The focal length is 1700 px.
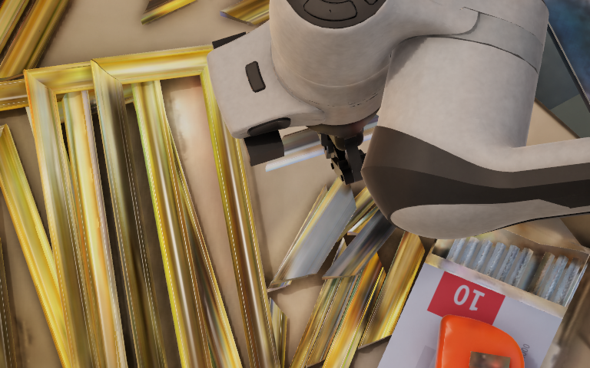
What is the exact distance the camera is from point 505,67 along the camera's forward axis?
1.056 m

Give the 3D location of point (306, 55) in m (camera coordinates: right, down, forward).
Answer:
(0.007, -0.081, 1.069)

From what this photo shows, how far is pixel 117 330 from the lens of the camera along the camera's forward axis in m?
1.408

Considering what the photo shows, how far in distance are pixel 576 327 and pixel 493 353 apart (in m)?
0.108

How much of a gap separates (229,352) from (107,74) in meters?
0.258

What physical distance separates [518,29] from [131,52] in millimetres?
513

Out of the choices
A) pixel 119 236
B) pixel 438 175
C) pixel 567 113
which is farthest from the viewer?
pixel 567 113

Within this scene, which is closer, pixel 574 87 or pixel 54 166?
pixel 54 166

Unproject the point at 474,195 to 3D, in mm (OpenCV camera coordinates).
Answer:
(109, 7, 1031)

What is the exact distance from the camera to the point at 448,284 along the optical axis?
4.618 feet

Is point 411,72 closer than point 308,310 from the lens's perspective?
Yes

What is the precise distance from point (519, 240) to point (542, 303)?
0.062 meters

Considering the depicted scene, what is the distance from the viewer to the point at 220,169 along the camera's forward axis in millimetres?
1439

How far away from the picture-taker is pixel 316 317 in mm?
1423

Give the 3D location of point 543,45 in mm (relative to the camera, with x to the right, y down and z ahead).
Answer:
(160, -89, 1095)

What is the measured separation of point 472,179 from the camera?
1027mm

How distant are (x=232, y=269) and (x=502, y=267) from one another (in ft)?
0.746

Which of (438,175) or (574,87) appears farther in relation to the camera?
(574,87)

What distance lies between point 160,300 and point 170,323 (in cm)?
2.2

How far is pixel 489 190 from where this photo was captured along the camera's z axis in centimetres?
102.5

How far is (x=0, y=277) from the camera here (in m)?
1.425

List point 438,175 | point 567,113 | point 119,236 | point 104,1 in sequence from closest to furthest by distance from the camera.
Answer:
point 438,175, point 119,236, point 104,1, point 567,113

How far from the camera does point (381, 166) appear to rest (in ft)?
3.445
